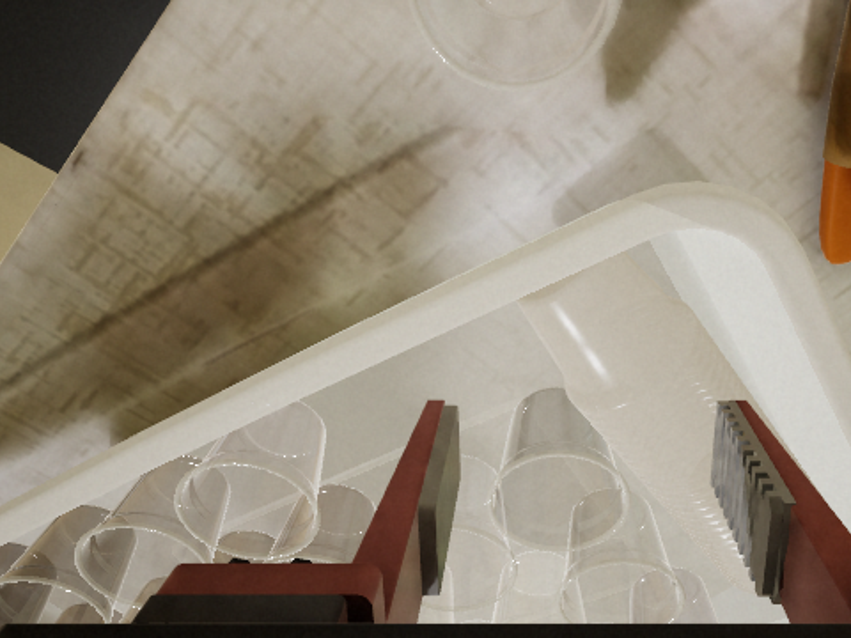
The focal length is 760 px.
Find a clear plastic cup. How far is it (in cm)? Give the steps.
Pixel: (578, 475)
Endpoints: (508, 430), (597, 543)
Size in pixels = √((597 − 508)² + (543 − 430)²) = 144 px
Physical size ≈ 4.6 cm
Distance from the camera = focal length × physical size ÷ size in pixels = 760 × 4.6 ÷ 144 = 24.3 cm
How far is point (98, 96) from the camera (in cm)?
70.3
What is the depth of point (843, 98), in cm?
19.6
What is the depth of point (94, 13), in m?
0.662
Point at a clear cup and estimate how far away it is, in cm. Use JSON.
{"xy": [226, 493], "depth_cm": 25.8}
